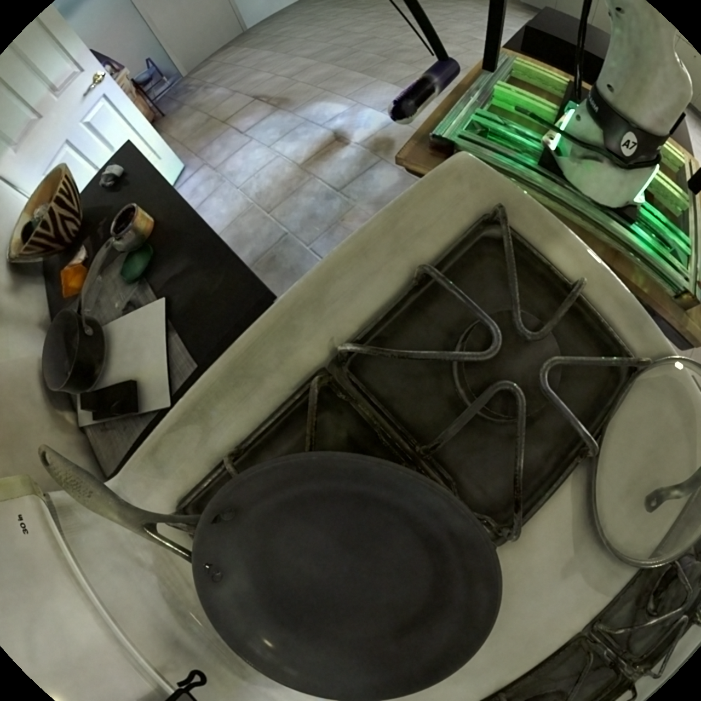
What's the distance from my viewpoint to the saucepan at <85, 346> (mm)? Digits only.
441
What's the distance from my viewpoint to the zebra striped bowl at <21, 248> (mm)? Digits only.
536
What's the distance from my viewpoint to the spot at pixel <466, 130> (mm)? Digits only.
381
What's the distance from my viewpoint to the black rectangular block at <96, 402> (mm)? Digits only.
461
